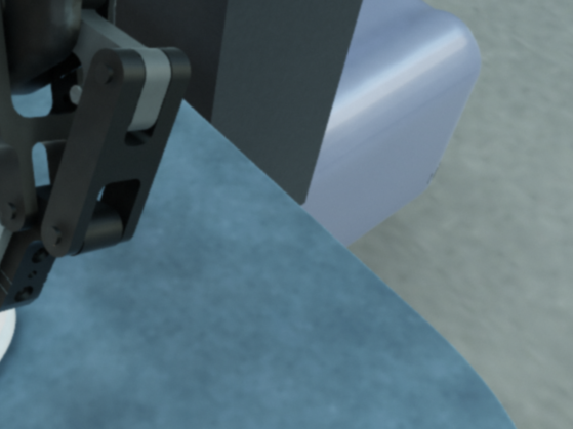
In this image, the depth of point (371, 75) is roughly 95 centimetres.
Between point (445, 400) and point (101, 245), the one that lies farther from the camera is point (445, 400).
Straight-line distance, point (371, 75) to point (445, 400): 65 centimetres.
